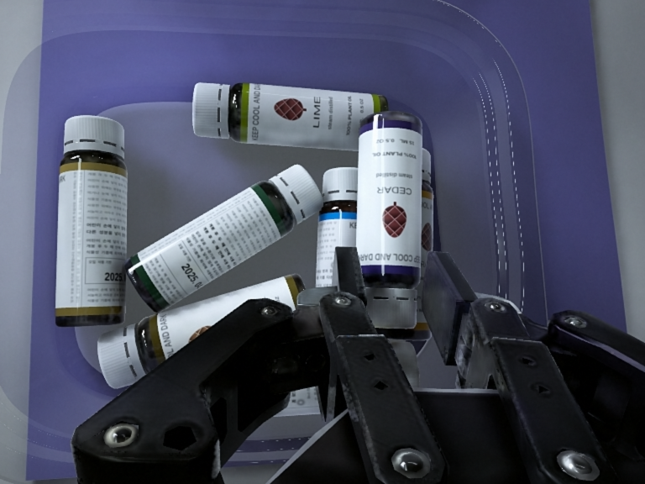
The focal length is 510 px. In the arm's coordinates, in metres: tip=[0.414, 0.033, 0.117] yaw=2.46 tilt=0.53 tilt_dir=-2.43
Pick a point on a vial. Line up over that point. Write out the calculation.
Vial: pixel (388, 137)
Spot straight below the gripper: (374, 277)
Error right in the picture ≈ -0.002 m
Error up in the picture ≈ 0.049 m
Picture right, in the arm's axes = (cos(yaw), sin(yaw)) = (cos(2.46), sin(2.46)) = (-0.777, 0.630)
Picture up, in the arm's axes = (-sin(yaw), cos(yaw)) = (-0.630, -0.777)
Move = error right * picture right + error up * picture up = -0.002 * (-0.777, 0.630) + 0.049 * (-0.630, -0.777) = (-0.029, -0.039) m
Goal = tip + move = (0.414, 0.033) + (-0.029, -0.039) = (0.385, -0.006) m
Length of the move = sqrt((-0.029)^2 + (-0.039)^2) = 0.049 m
Already lined up (within 0.02 m)? 0.049 >= 0.02, so no
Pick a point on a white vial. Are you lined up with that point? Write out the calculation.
White vial: pixel (101, 218)
Spot straight below the gripper: (374, 277)
Error right in the picture ≈ -0.102 m
Error up in the picture ≈ 0.016 m
Picture right, in the arm's axes = (cos(yaw), sin(yaw)) = (cos(2.46), sin(2.46)) = (-0.777, 0.630)
Picture up, in the arm's axes = (-sin(yaw), cos(yaw)) = (-0.630, -0.777)
Move = error right * picture right + error up * picture up = -0.102 * (-0.777, 0.630) + 0.016 * (-0.630, -0.777) = (0.069, -0.077) m
Goal = tip + move = (0.414, 0.033) + (0.069, -0.077) = (0.483, -0.044) m
Length of the move = sqrt(0.069^2 + (-0.077)^2) = 0.103 m
Lined up (within 0.02 m)? 0.103 >= 0.02, so no
